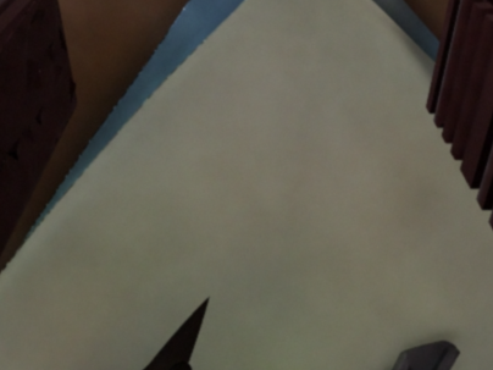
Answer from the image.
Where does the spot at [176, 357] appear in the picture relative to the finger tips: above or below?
The spot at [176, 357] appears below the finger tips in the picture.

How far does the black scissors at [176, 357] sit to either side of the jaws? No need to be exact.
The horizontal offset in the image from the tool tip to the black scissors at [176, 357] is 0.02 m to the left.

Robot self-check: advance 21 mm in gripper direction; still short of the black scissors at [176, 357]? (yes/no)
yes

